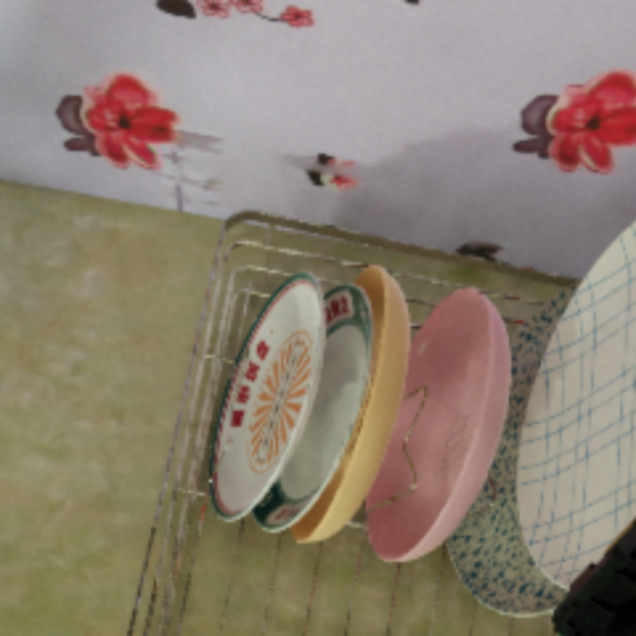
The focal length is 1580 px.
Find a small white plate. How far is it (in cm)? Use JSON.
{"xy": [242, 470], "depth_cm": 113.6}
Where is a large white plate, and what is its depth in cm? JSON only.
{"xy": [597, 433], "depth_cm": 99.0}
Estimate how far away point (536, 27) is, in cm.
97.8
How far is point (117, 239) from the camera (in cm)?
123.1
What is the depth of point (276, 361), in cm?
114.0
